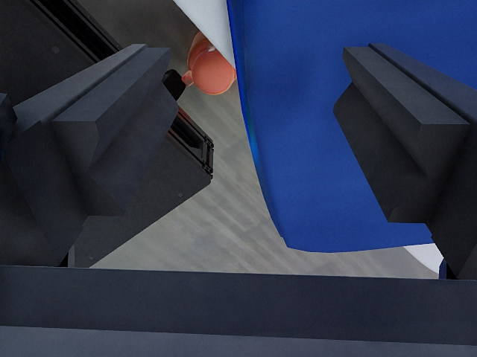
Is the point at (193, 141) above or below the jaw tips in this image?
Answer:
below
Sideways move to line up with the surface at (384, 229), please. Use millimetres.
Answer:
75mm to the right
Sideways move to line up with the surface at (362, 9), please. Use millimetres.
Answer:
38mm to the right
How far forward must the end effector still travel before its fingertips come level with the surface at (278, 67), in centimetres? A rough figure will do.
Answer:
2cm
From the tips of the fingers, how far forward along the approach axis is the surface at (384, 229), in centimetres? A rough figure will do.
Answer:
3cm
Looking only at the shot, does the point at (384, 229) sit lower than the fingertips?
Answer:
yes
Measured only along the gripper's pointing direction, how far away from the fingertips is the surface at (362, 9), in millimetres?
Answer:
24mm
